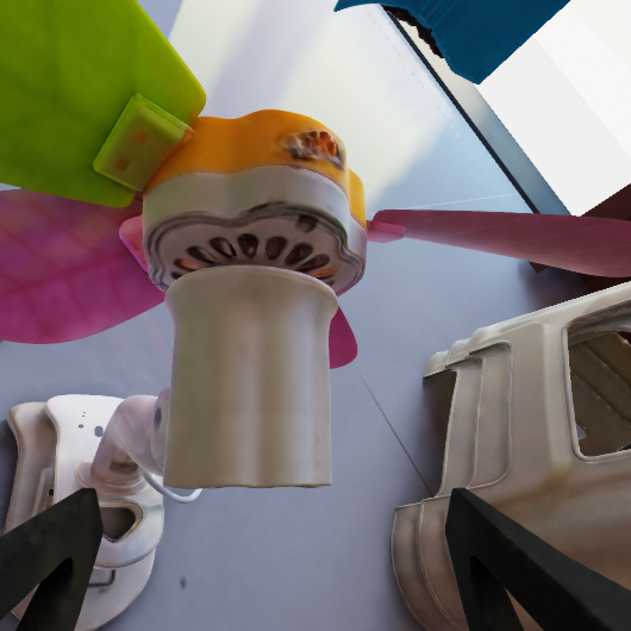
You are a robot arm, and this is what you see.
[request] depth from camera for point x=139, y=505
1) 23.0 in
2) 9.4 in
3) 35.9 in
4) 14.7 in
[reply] 2
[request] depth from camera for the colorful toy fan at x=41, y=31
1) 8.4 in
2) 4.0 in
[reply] 2
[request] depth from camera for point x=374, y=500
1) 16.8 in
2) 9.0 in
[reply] 1
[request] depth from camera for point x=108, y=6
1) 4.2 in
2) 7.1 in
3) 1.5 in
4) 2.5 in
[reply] 1
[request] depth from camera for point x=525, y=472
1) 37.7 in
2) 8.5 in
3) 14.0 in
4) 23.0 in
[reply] 3
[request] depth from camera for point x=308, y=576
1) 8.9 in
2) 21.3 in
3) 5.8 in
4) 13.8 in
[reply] 4
